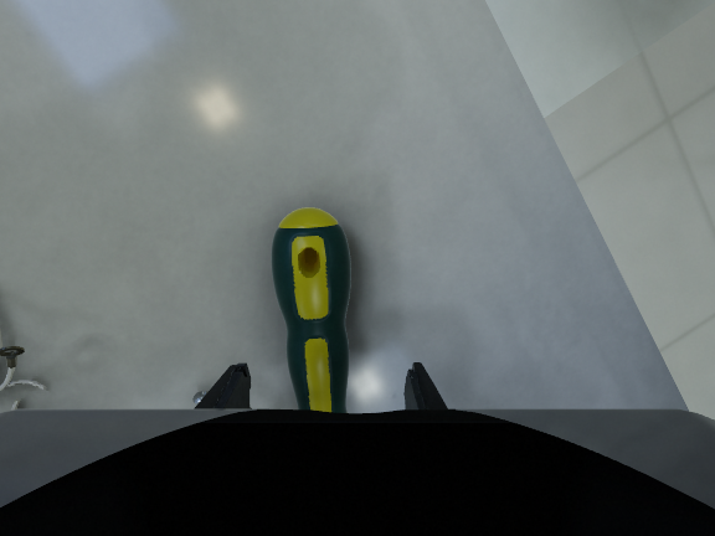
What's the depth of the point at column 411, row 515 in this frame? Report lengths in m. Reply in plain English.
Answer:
0.018 m or so.
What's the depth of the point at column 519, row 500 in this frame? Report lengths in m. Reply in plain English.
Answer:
About 0.018 m from the camera.
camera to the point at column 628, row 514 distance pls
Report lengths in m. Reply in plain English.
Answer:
I'd estimate 0.018 m.
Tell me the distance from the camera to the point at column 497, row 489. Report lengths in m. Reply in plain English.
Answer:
Roughly 0.018 m from the viewpoint.
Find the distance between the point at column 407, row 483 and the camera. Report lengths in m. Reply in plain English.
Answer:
Depth: 0.017 m.
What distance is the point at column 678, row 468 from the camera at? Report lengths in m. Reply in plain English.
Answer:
The depth is 0.013 m.
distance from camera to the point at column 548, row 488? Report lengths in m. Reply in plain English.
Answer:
It's 0.018 m away.
